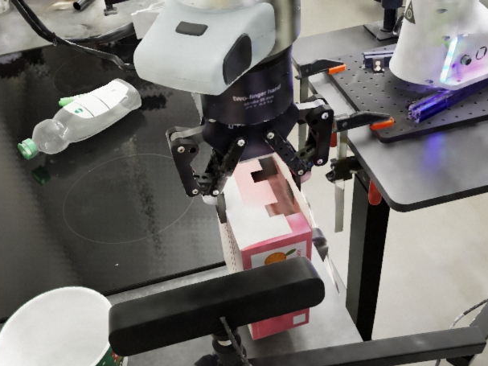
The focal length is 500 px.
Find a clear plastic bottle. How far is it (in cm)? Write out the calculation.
Position in the image: (105, 112)
Edge pixels: (35, 144), (136, 89)
Apparent span = √((136 − 35)² + (144 − 89)²) = 115 px
Real span ≈ 20.4 cm
Distance from the camera = focal length × real span / apparent span = 500 × 20.4 / 115 = 88.7 cm
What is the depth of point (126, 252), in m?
0.690
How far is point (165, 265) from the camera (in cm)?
66.5
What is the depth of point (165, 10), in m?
0.335
